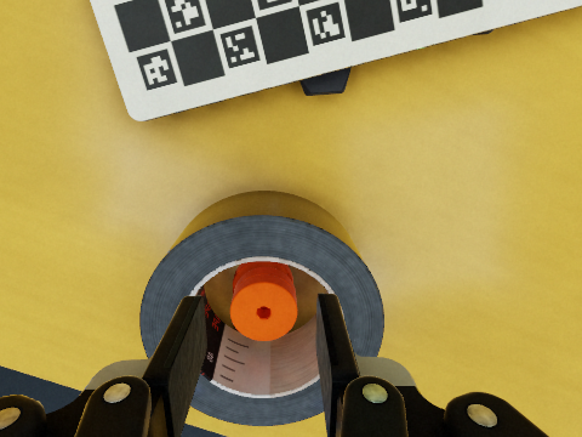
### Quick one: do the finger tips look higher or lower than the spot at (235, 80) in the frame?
lower

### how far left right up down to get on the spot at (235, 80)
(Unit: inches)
left: 0.6 inches, up: 3.1 inches

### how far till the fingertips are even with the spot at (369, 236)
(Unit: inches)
3.7 inches

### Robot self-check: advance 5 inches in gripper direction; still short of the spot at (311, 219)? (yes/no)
no

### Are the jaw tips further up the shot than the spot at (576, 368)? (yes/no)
yes

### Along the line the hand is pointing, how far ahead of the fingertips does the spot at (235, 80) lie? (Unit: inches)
3.0 inches

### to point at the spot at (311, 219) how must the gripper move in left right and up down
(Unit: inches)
right: 0.8 inches, up: 0.7 inches

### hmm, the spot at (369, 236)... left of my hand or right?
right

